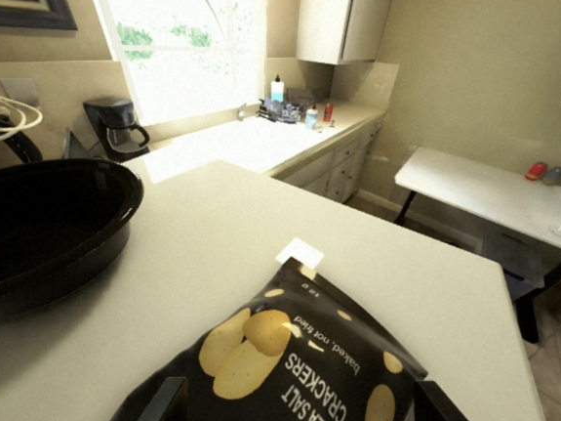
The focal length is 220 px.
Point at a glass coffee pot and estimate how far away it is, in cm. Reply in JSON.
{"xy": [121, 138], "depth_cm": 88.9}
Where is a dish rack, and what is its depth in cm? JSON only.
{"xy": [295, 111], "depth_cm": 160.4}
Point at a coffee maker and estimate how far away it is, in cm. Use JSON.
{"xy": [120, 114], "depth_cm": 84.8}
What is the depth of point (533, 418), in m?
0.140
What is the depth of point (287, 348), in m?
0.119
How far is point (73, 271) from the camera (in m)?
0.170
